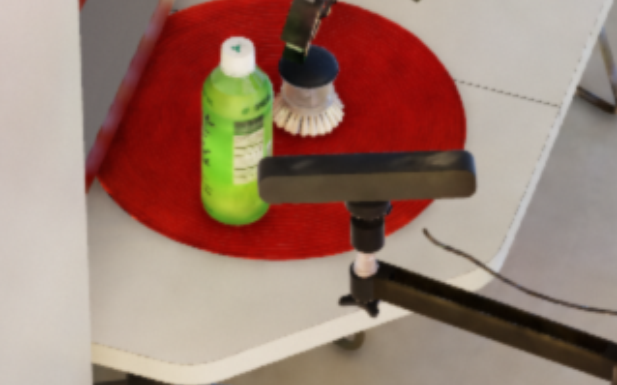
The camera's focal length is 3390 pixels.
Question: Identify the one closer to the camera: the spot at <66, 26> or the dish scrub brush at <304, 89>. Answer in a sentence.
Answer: Between the dish scrub brush at <304, 89> and the spot at <66, 26>, the nearer to the camera turns out to be the spot at <66, 26>.

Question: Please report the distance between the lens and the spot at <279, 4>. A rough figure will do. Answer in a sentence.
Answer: The spot at <279, 4> lies at roughly 3.5 metres from the camera.

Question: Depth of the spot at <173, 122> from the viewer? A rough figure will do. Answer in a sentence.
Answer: In this image, the depth of the spot at <173, 122> is roughly 3.3 metres.

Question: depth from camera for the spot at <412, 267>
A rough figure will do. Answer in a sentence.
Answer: From the viewpoint of this photo, the spot at <412, 267> is 3.2 metres away.

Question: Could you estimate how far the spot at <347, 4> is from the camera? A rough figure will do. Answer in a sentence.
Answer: Seen from the camera, the spot at <347, 4> lies at a depth of 3.5 metres.

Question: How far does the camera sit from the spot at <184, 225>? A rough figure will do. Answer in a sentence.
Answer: The scene depth at the spot at <184, 225> is 3.2 metres.

